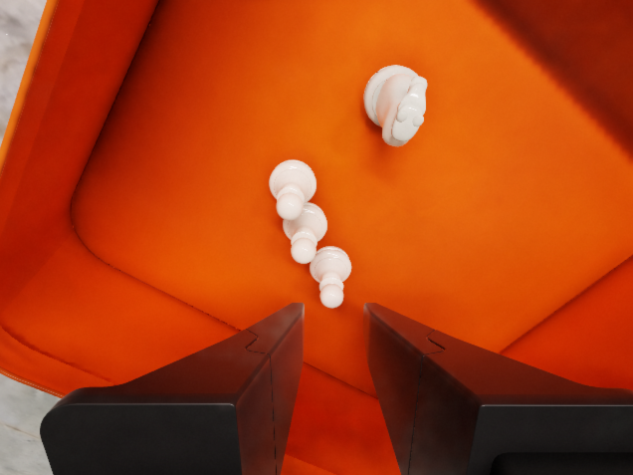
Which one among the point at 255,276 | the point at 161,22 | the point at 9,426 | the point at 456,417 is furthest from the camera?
the point at 9,426

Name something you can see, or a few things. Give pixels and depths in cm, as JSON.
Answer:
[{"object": "white chess knight", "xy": [384, 99], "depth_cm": 10.9}, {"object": "white chess pawn", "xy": [332, 258], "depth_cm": 14.5}]

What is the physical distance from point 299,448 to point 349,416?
0.035 m

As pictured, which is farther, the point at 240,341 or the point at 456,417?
the point at 240,341

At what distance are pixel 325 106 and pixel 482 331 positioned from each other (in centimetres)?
11.9

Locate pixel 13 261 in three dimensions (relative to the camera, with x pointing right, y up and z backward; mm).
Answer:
(-90, -7, -117)

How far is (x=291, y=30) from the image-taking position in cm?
11.3

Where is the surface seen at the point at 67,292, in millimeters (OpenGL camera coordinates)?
(-86, -19, -136)

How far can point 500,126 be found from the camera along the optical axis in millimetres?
127

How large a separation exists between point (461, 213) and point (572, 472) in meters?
0.099

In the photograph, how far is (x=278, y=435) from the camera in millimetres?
87

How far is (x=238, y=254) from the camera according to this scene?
0.502ft

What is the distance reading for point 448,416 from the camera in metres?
0.066

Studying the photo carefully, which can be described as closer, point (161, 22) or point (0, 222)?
point (0, 222)

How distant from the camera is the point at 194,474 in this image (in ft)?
0.199

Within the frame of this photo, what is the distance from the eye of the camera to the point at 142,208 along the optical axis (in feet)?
0.469

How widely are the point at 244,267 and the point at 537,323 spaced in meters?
0.127

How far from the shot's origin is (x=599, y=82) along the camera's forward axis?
0.120 metres
